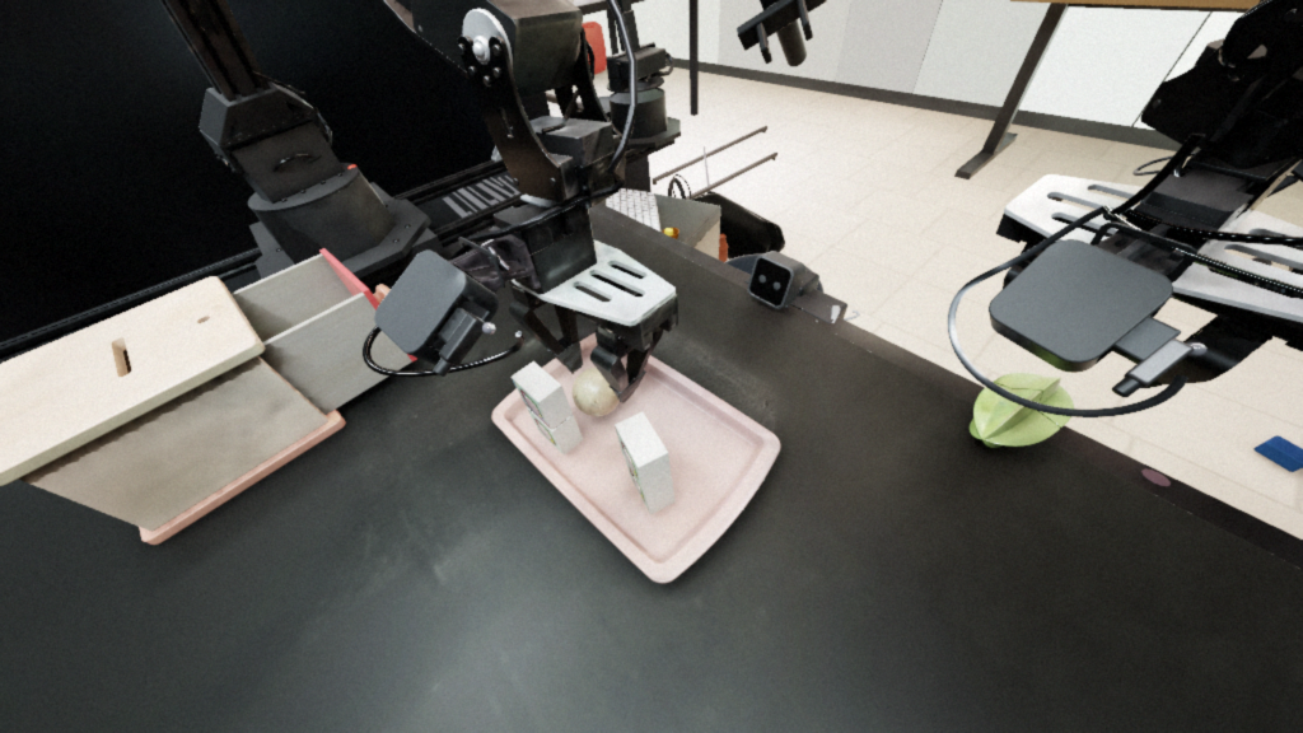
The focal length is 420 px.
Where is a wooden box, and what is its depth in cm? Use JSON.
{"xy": [246, 383], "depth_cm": 32.3}
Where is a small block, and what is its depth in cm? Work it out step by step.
Pixel: (547, 401)
Edge pixels: (522, 369), (563, 420)
Size in pixels = √((563 - 522)² + (420 - 369)²) = 65 px
Physical size ≈ 4.9 cm
Distance from the camera = focal length × physical size / size in pixels = 420 × 4.9 / 65 = 31.7 cm
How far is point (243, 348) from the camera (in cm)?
30.7
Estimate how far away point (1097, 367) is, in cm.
129.5
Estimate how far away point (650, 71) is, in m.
0.710
